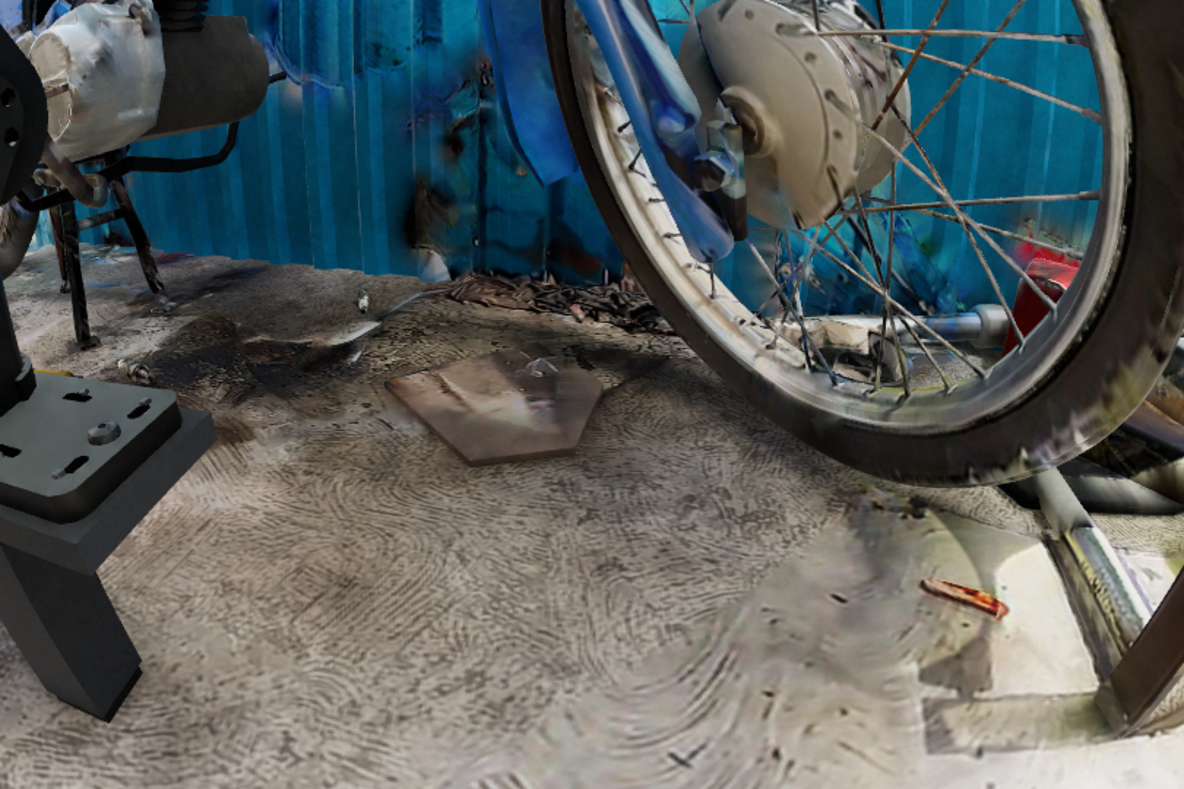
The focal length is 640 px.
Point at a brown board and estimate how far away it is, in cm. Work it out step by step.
Location: (519, 418)
Edge pixels: (415, 417), (602, 392)
Apparent size = √((602 − 415)² + (417 − 392)²) = 189 px
Physical size ≈ 16.1 cm
Depth = focal length × physical size ÷ apparent size = 640 × 16.1 ÷ 189 = 54.5 cm
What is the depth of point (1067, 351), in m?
0.23
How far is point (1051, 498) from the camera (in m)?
0.35
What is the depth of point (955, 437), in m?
0.32
